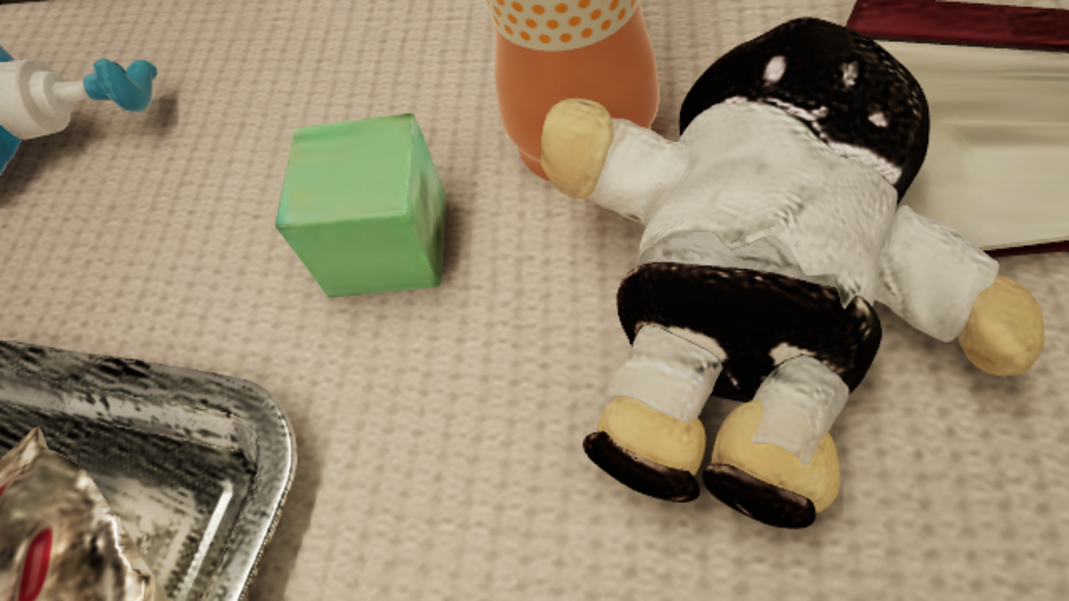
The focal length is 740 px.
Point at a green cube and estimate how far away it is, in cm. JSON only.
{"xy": [366, 206], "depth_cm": 26.5}
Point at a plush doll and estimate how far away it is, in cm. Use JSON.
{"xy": [729, 281], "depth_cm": 21.7}
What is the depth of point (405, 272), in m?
0.29
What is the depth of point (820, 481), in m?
0.22
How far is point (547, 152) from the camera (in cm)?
25.7
